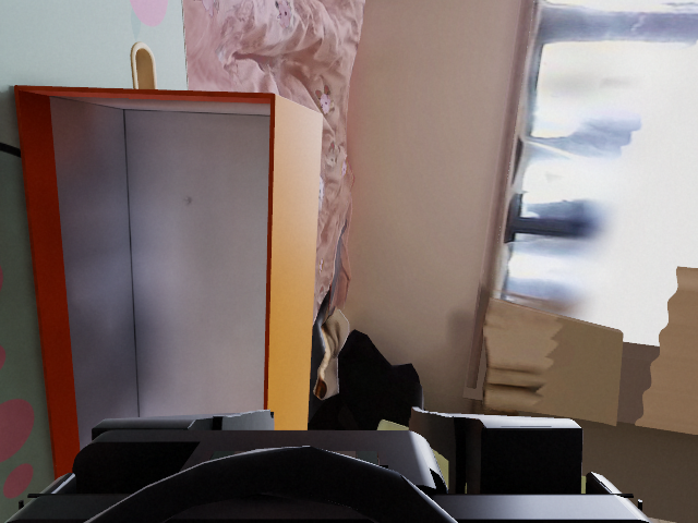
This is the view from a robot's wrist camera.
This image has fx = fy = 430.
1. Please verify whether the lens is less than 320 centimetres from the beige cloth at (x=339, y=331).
yes
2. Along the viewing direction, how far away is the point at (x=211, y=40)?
Approximately 56 centimetres.
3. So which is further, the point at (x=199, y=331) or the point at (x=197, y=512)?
That would be the point at (x=199, y=331).
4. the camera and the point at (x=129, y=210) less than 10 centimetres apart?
no
